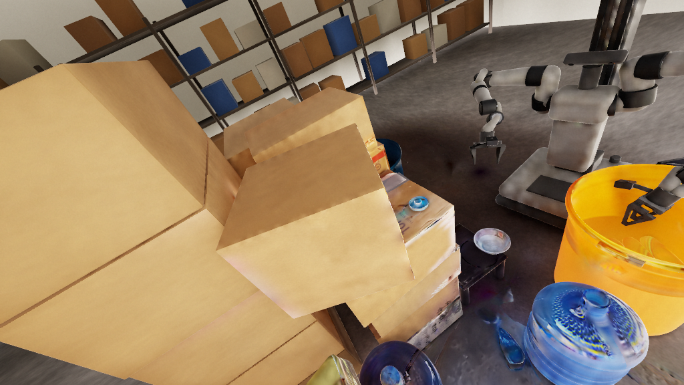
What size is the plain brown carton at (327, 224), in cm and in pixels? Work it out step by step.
Actual span ≈ 32.7 cm
Endpoints: (231, 265), (388, 199)
Span in the image = sqrt((388 - 231)^2 + (265 - 199)^2) = 170 px
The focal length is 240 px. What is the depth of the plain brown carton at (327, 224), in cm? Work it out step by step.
Distance = focal length * actual span / span in the image = 240 * 32.7 / 170 = 46.2 cm
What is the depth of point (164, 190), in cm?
44.6
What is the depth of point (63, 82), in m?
0.333
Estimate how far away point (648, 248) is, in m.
0.957
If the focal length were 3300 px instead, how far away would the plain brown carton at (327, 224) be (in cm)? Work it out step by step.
Distance = focal length * actual span / span in the image = 3300 * 32.7 / 170 = 634.8 cm
